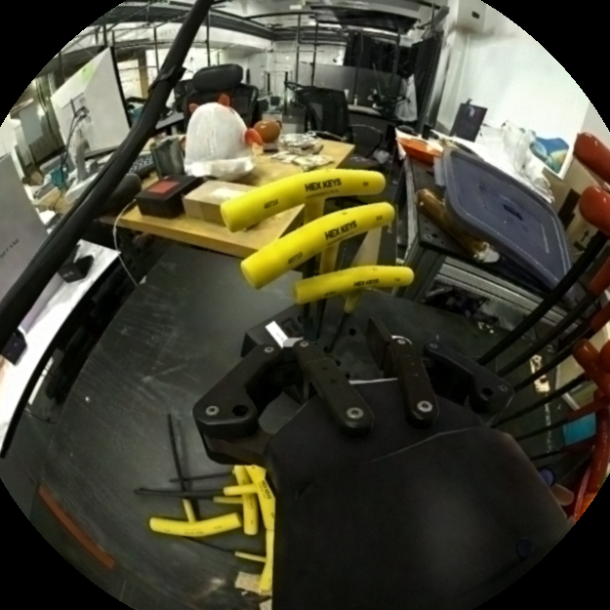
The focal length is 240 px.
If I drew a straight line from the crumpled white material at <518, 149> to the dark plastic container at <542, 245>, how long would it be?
About 252 mm

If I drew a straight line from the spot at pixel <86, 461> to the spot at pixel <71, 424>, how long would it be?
About 61 mm

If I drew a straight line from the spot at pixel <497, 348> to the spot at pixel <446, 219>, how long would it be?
About 241 mm

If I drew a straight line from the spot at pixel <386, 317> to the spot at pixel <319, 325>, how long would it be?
About 137 mm

